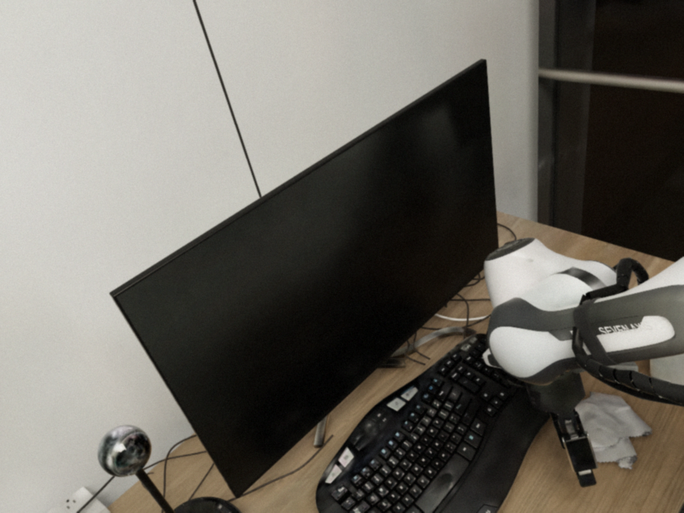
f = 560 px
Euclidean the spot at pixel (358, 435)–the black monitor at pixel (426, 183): 442 mm
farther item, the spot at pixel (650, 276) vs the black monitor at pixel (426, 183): The spot at pixel (650, 276)
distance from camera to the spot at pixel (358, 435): 945 mm
